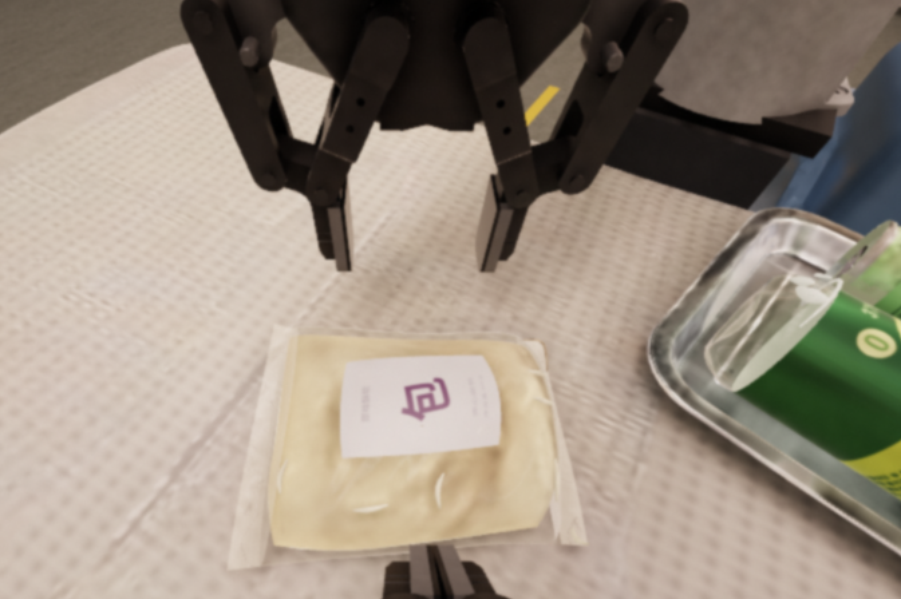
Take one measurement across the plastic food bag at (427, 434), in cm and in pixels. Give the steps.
Physical size ≈ 13.1 cm
Opposite edges: (249, 447), (560, 425)
Size in the image = √((560 − 249)² + (447 − 425)²) = 312 px
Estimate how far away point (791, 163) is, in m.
0.469
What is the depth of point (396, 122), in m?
0.145
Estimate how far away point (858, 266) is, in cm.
21.3
